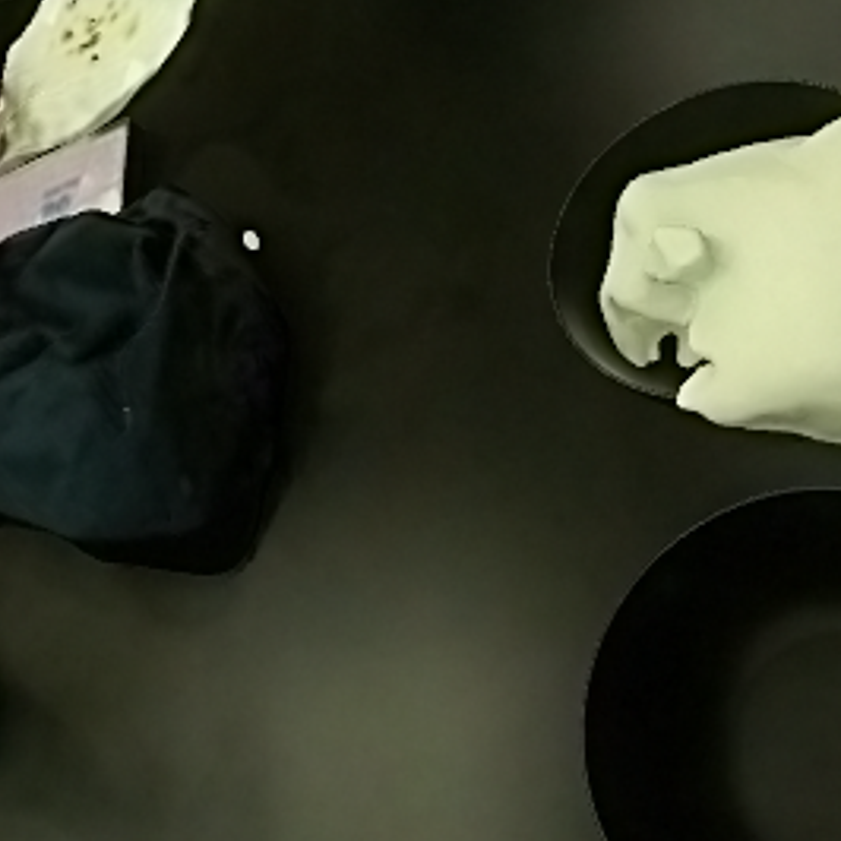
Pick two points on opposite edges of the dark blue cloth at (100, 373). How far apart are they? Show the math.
Real size ≈ 18.9 cm
Endpoints: (76, 546), (124, 209)
Size in the image = √((124 - 76)² + (546 - 209)²) = 340 px
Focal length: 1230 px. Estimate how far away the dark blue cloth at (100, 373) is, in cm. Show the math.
Depth = focal length · real size / size in the image = 1230 · 18.9 / 340 = 68.4 cm
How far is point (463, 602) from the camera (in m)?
0.587
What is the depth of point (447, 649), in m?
0.578
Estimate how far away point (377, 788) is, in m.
0.558
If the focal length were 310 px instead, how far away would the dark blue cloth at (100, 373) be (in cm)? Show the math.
Depth = focal length · real size / size in the image = 310 · 18.9 / 340 = 17.2 cm
